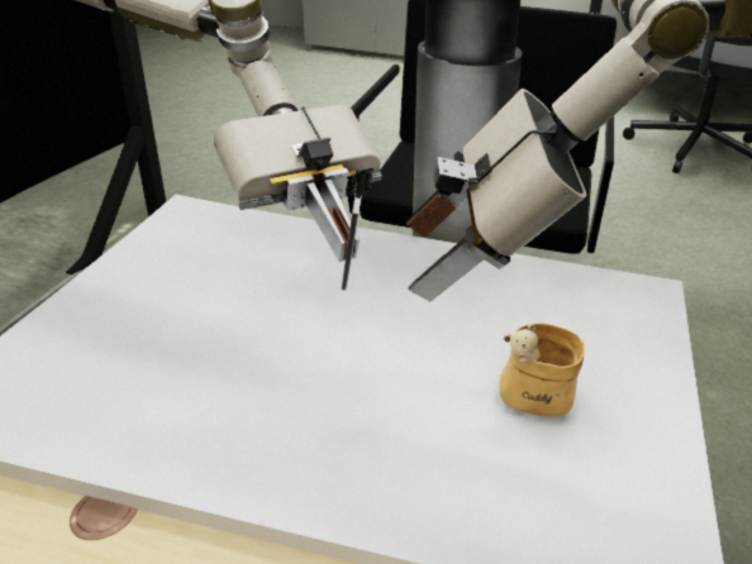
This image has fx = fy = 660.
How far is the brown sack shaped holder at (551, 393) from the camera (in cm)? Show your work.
True span ≈ 9.6 cm
Opposite edges: (530, 413), (548, 323)
Apparent span = √((548 - 530)² + (413 - 323)²) = 92 px
Distance = focal length × true span / apparent span = 660 × 9.6 / 92 = 68.9 cm
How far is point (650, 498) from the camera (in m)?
0.632
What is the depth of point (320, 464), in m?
0.644
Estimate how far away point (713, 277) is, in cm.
217.2
